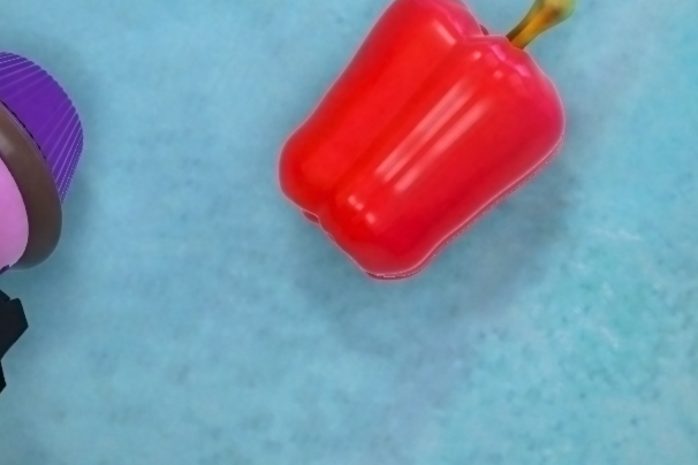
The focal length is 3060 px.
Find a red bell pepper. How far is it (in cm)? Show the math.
Position in the image: (376, 144)
Opposite edges: (366, 35), (525, 183)
Apparent span = sqrt((525 - 366)^2 + (183 - 35)^2) = 217 px
Physical span ≈ 4.6 cm
Distance = focal length * physical span / apparent span = 3060 * 4.6 / 217 = 64.9 cm
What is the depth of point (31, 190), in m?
0.640
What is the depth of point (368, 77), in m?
0.645
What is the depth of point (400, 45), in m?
0.644
